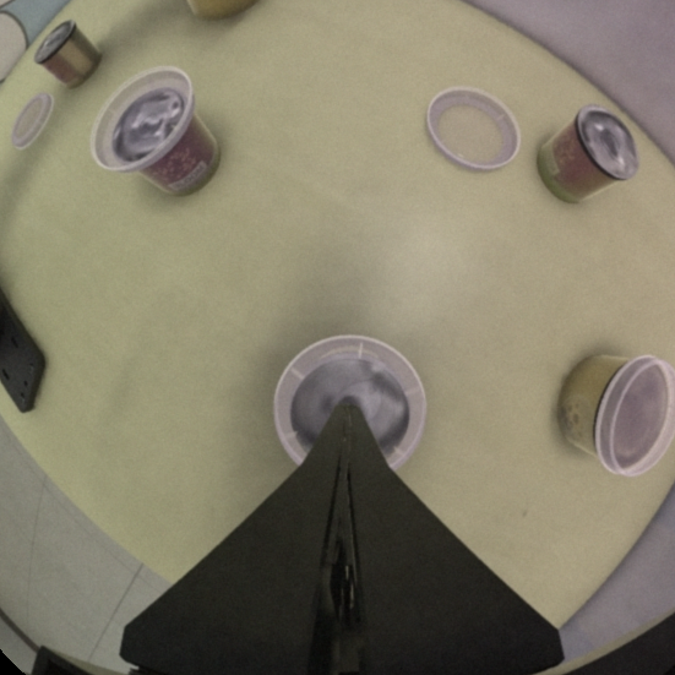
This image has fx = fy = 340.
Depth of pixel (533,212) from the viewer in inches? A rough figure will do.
8 in
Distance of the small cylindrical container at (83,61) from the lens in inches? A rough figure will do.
8 in
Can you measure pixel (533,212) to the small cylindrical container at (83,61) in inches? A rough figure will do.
18 in
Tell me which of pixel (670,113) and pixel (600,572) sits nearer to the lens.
pixel (670,113)
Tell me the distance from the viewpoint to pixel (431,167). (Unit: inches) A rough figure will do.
8 in
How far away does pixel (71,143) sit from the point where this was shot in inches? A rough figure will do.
9 in
